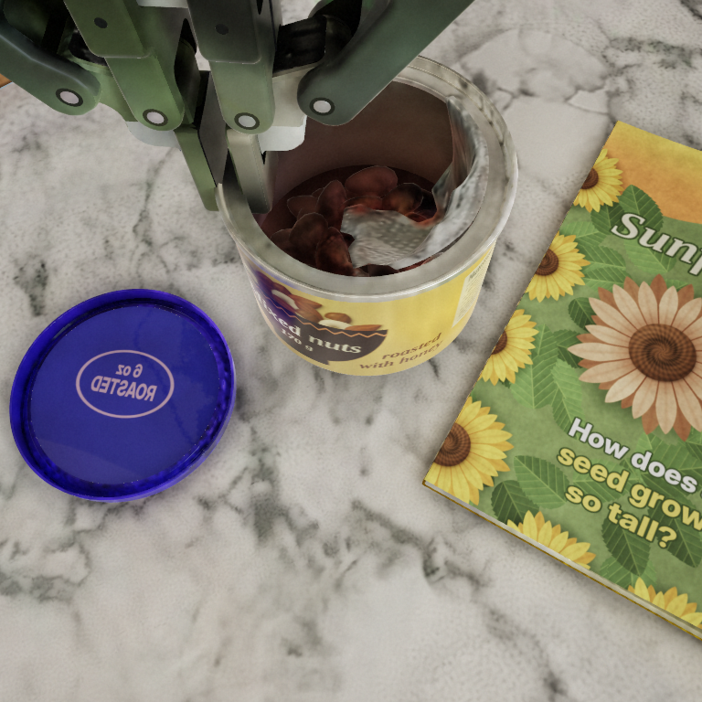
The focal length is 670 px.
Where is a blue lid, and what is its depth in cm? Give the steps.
Location: (104, 398)
Opposite edges: (18, 448), (227, 343)
Size in the image = sqrt((227 - 18)**2 + (448 - 343)**2) = 234 px
Physical size ~ 8.8 cm
Depth = focal length * physical size / size in the image = 670 * 8.8 / 234 = 25.2 cm
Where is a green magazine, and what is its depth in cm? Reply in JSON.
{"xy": [597, 421], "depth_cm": 24.7}
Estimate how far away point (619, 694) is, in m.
0.222
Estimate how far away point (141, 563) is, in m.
0.240
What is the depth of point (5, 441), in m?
0.259
